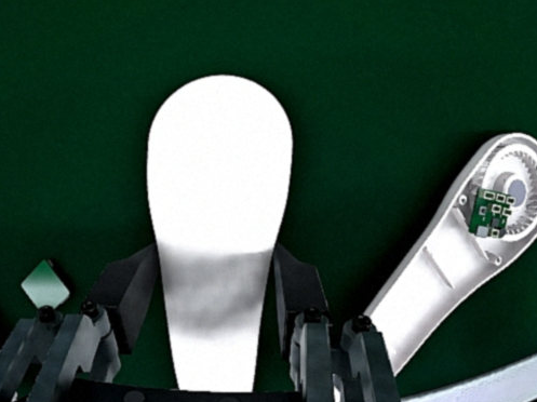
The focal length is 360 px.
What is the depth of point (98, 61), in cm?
17.6
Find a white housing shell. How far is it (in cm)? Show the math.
Pixel: (212, 329)
Endpoints: (154, 230), (276, 236)
Size in pixels = √((276 - 154)² + (236 - 230)²) = 122 px
Real size ≈ 4.9 cm
Depth = focal length · real size / size in pixels = 360 · 4.9 / 122 = 14.5 cm
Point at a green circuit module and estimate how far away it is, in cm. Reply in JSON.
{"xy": [494, 202], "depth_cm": 15.2}
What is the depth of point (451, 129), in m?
0.175
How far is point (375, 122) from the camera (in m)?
0.175
